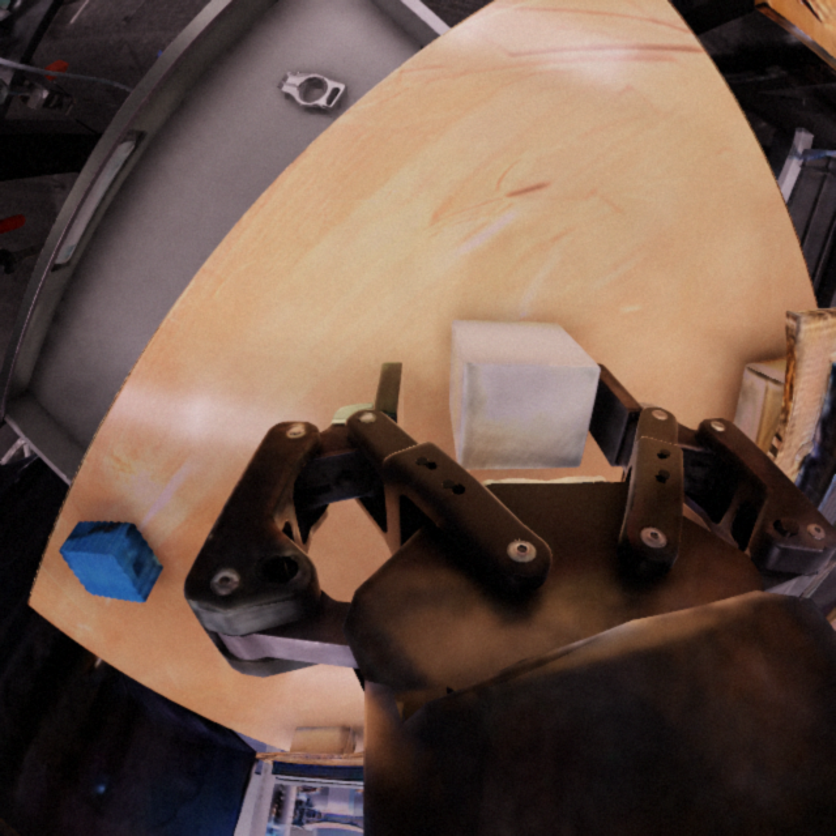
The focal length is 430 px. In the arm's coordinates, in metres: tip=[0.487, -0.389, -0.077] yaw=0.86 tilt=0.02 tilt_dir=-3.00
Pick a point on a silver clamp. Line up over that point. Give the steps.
Silver clamp: pixel (295, 81)
Spot straight below the gripper: (484, 361)
Gap right in the image ≈ -0.126 m
Gap up in the image ≈ 0.177 m
Image right, in the arm's axes = (cos(yaw), sin(yaw)) = (cos(0.86), sin(0.86)) = (0.652, 0.758)
Image up, in the arm's axes = (-sin(yaw), cos(yaw)) = (-0.758, 0.652)
Move = gap right × image right + gap up × image up = -0.126 × (0.652, 0.758) + 0.177 × (-0.758, 0.652) = (-0.216, 0.020) m
New position = tip + move = (0.487, -0.389) + (-0.216, 0.020) = (0.271, -0.369) m
Length of the move = √((-0.216)² + 0.020²) = 0.217 m
Lined up to begin with (within 0.02 m)? 0.217 ≥ 0.02, so no
